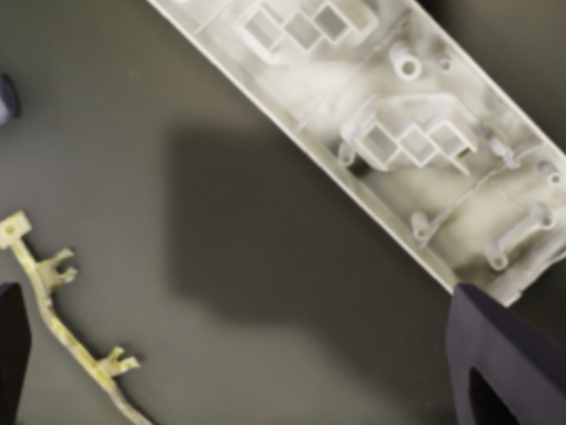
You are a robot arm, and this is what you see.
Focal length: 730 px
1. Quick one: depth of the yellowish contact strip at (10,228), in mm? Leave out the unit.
288
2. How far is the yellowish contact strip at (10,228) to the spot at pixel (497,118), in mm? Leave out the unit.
189
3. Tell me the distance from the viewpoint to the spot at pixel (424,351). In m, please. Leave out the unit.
0.291
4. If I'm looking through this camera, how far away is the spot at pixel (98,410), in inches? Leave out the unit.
12.5
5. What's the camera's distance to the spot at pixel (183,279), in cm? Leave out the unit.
29.2
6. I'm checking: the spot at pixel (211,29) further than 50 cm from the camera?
No
